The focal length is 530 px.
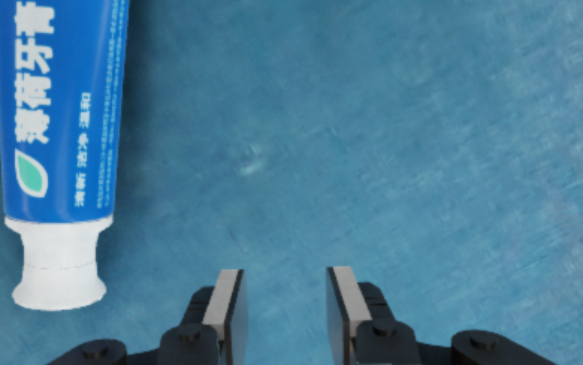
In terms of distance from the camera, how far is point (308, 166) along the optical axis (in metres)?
0.209

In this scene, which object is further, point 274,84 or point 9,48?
point 274,84

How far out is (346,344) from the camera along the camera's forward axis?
0.120 m

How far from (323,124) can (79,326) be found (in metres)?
0.133

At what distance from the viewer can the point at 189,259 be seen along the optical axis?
0.216 m

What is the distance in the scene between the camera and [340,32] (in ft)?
0.652

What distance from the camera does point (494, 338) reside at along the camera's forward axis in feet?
0.344

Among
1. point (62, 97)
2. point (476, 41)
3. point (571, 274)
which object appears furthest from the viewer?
point (571, 274)

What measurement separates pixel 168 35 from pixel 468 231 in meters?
0.140

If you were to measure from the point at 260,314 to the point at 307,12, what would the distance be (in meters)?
0.122

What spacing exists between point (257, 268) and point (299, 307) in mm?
24

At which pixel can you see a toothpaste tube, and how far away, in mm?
(84, 3), 171 mm

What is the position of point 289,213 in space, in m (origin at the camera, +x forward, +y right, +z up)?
(0.213, -0.001, -0.012)

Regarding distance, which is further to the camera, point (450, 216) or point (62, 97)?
point (450, 216)

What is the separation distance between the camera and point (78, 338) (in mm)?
223

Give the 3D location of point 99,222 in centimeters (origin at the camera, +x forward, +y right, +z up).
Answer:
(18.5, -6.8, -1.4)

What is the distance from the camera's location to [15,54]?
0.170m

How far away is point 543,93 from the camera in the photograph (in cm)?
20.5
